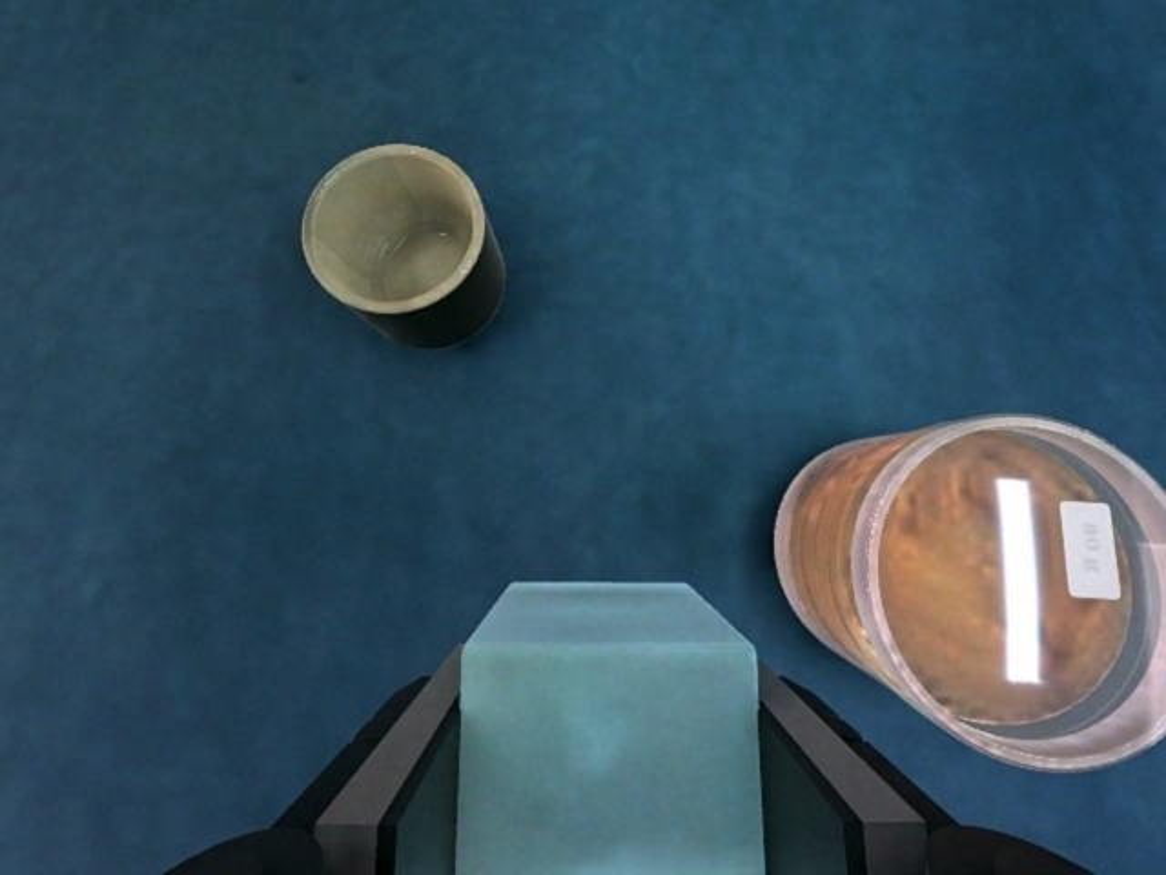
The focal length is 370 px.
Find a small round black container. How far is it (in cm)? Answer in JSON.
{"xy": [421, 272], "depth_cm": 14.7}
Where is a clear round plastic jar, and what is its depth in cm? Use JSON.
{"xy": [904, 576], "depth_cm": 9.5}
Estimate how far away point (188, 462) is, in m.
0.15
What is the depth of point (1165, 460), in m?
0.15
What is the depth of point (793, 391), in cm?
15.1
